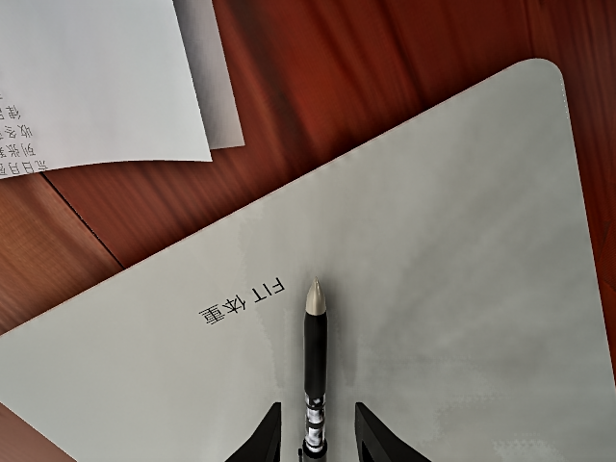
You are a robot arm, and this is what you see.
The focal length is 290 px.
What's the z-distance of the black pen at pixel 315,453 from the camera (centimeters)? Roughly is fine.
About 14 centimeters from the camera.
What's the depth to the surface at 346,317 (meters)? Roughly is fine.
Close to 0.12 meters.
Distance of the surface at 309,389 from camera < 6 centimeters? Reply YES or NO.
NO
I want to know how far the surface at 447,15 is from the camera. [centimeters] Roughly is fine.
The camera is 10 centimeters from the surface at 447,15.
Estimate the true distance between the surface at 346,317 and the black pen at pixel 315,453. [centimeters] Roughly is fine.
Somewhere around 7 centimeters.
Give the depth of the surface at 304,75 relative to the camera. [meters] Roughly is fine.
I'd estimate 0.11 meters.
